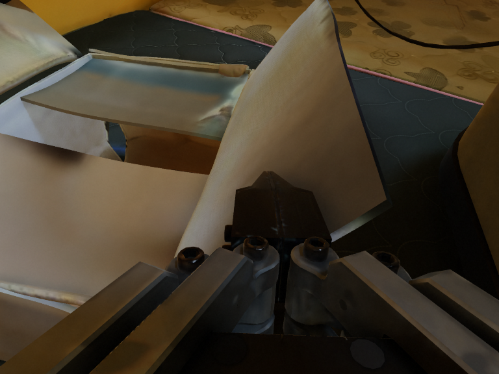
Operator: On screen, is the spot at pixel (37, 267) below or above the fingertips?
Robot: below
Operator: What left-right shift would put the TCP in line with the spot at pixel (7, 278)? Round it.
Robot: left by 6 inches
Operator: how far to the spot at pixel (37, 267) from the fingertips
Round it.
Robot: 7 inches
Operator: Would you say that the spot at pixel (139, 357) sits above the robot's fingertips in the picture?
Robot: no
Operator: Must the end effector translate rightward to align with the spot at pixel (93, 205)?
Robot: no
